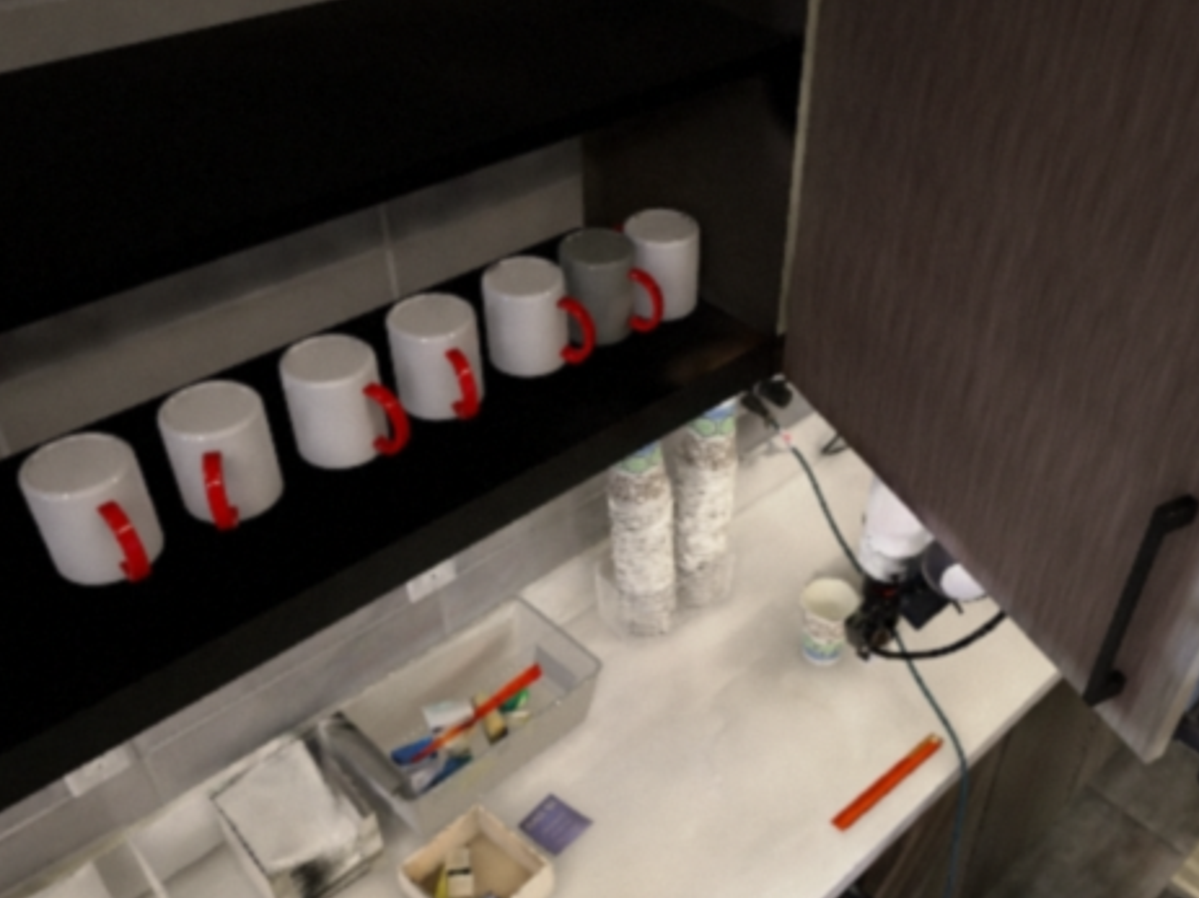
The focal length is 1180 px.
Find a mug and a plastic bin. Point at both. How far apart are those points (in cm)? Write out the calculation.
Mug: pixel (340, 371), depth ≈ 104.8 cm
Plastic bin: pixel (490, 658), depth ≈ 173.3 cm
Offset across the image ≈ 35.7 cm
Depth offset = 173.3 − 104.8 = 68.5 cm
Total distance = √(offset across the image² + depth offset²) = √(35.7² + 68.5²) = 77.2 cm
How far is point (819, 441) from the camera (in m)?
2.16
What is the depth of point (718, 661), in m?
1.81
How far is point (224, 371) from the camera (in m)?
1.19
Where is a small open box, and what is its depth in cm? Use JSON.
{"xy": [516, 865], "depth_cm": 151.8}
